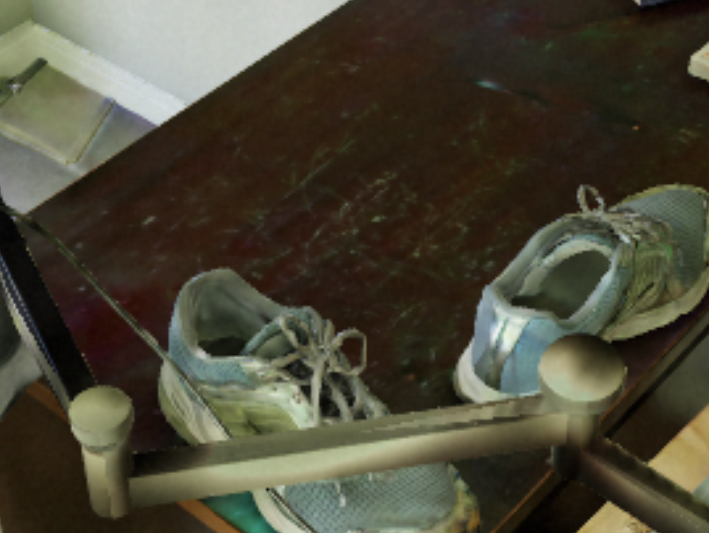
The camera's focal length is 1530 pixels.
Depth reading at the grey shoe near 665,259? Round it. It's about 4 feet away.
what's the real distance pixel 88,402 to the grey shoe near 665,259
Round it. Close to 2 feet.
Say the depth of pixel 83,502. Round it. 4 feet or so.
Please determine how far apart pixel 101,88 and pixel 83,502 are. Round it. approx 5 feet
